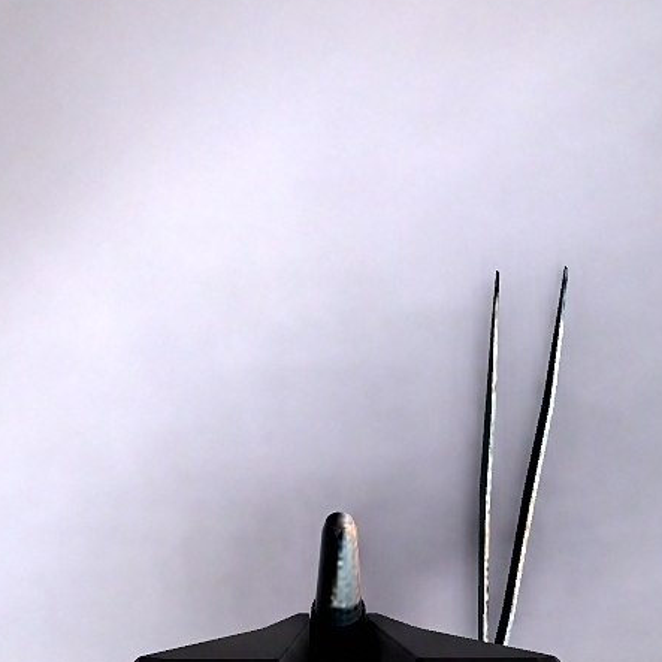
the point at (x=295, y=652)-the tweezers at (x=538, y=456) closer to camera:
the point at (x=295, y=652)
camera-to-point at (x=272, y=602) distance:
22 cm
depth at the point at (x=94, y=235):
17 cm
distance camera to the point at (x=253, y=425):
20 cm
the point at (x=588, y=596) or the point at (x=437, y=218) in front:
the point at (x=437, y=218)
the point at (x=253, y=425) distance from the tweezers at (x=538, y=456):
6 cm
